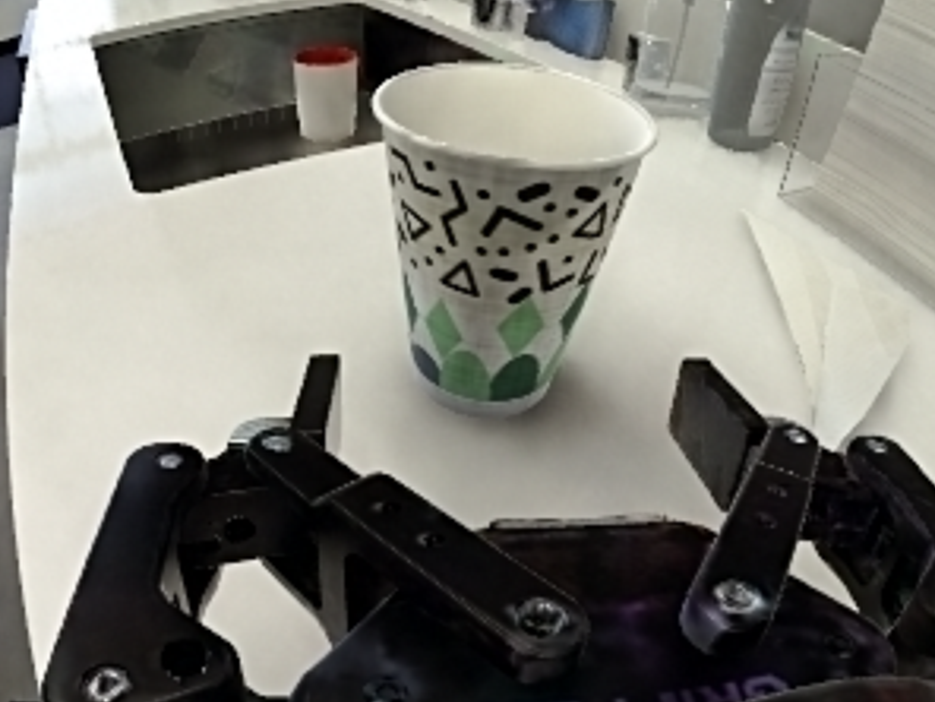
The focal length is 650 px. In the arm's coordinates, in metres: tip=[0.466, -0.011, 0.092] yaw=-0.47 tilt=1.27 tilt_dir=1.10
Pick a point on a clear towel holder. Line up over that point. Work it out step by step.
Clear towel holder: at (879, 156)
Going straight down, the gripper lands at: (479, 511)
Offset right in the image ≈ 0.272 m
Offset up in the image ≈ 0.186 m
Image right, in the arm's axes = (cos(yaw), sin(yaw)) = (cos(-0.47), sin(-0.47)) = (0.892, -0.453)
Image up, in the arm's axes = (-sin(yaw), cos(yaw)) = (0.453, 0.892)
Move = offset right × image right + offset up × image up = 0.272 × (0.892, -0.453) + 0.186 × (0.453, 0.892) = (0.327, 0.043) m
New position = tip + move = (0.466, -0.011) + (0.327, 0.043) = (0.793, 0.032) m
Length of the move = √(0.327² + 0.043²) = 0.330 m
Lined up before the move (within 0.02 m)? 0.330 ≥ 0.02, so no
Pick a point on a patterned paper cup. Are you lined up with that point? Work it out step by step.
Patterned paper cup: at (472, 143)
Going straight down, the gripper lands at: (479, 511)
Offset right in the image ≈ 0.001 m
Offset up in the image ≈ 0.108 m
Image right, in the arm's axes = (cos(yaw), sin(yaw)) = (cos(-0.47), sin(-0.47)) = (0.892, -0.453)
Image up, in the arm's axes = (-sin(yaw), cos(yaw)) = (0.453, 0.892)
Move = offset right × image right + offset up × image up = 0.001 × (0.892, -0.453) + 0.108 × (0.453, 0.892) = (0.050, 0.096) m
New position = tip + move = (0.466, -0.011) + (0.050, 0.096) = (0.516, 0.085) m
Length of the move = √(0.050² + 0.096²) = 0.108 m
Lined up (within 0.02 m)? 0.108 ≥ 0.02, so no
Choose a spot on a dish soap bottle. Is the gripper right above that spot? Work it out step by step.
Dish soap bottle: at (759, 17)
Going straight down, the gripper lands at: (479, 511)
Offset right in the image ≈ 0.238 m
Offset up in the image ≈ 0.316 m
Image right, in the arm's axes = (cos(yaw), sin(yaw)) = (cos(-0.47), sin(-0.47)) = (0.892, -0.453)
Image up, in the arm's axes = (-sin(yaw), cos(yaw)) = (0.453, 0.892)
Move = offset right × image right + offset up × image up = 0.238 × (0.892, -0.453) + 0.316 × (0.453, 0.892) = (0.355, 0.174) m
New position = tip + move = (0.466, -0.011) + (0.355, 0.174) = (0.821, 0.163) m
Length of the move = √(0.355² + 0.174²) = 0.395 m
Lined up (within 0.02 m)? 0.395 ≥ 0.02, so no
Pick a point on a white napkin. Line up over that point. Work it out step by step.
White napkin: at (841, 377)
Going straight down, the gripper lands at: (479, 511)
Offset right in the image ≈ 0.179 m
Offset up in the image ≈ 0.056 m
Image right, in the arm's axes = (cos(yaw), sin(yaw)) = (cos(-0.47), sin(-0.47)) = (0.892, -0.453)
Image up, in the arm's axes = (-sin(yaw), cos(yaw)) = (0.453, 0.892)
Move = offset right × image right + offset up × image up = 0.179 × (0.892, -0.453) + 0.056 × (0.453, 0.892) = (0.185, -0.031) m
New position = tip + move = (0.466, -0.011) + (0.185, -0.031) = (0.651, -0.042) m
Length of the move = √(0.185² + (-0.031)²) = 0.188 m
Lined up before the move (within 0.02 m)? 0.188 ≥ 0.02, so no
